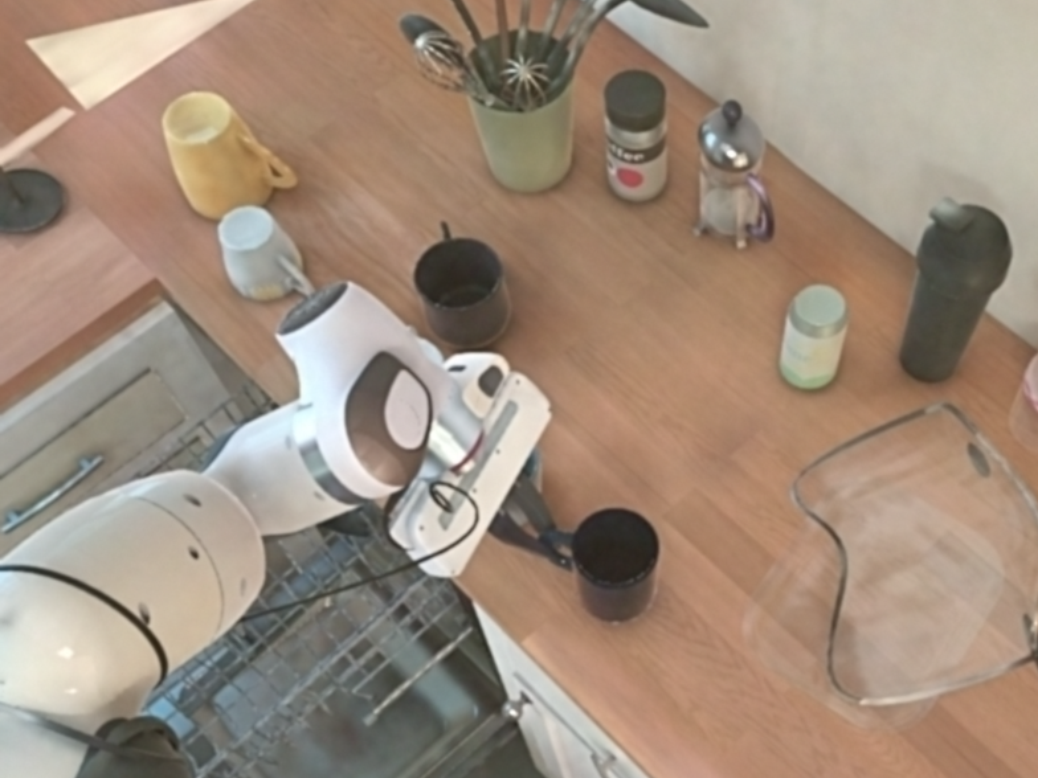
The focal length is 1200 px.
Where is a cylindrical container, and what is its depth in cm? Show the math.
Location: (812, 314)
Edges: (785, 331), (843, 341)
Span in the image = √((843 − 785)² + (341 − 331)²) = 59 px
Actual span ≈ 6.2 cm
Depth = focal length × actual span ÷ span in the image = 1200 × 6.2 ÷ 59 = 126.1 cm
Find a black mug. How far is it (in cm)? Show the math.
Location: (453, 278)
Edges: (415, 265), (508, 317)
Span in the image = √((508 − 415)² + (317 − 265)²) = 107 px
Actual span ≈ 11.4 cm
Depth = focal length × actual span ÷ span in the image = 1200 × 11.4 ÷ 107 = 127.9 cm
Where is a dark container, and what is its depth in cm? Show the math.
Location: (952, 254)
Edges: (915, 281), (986, 305)
Span in the image = √((986 − 915)² + (305 − 281)²) = 75 px
Actual span ≈ 7.5 cm
Depth = focal length × actual span ÷ span in the image = 1200 × 7.5 ÷ 75 = 120.0 cm
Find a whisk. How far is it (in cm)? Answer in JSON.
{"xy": [483, 95], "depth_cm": 131.6}
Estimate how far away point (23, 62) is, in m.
1.530
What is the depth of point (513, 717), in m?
1.481
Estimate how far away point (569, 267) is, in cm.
141.1
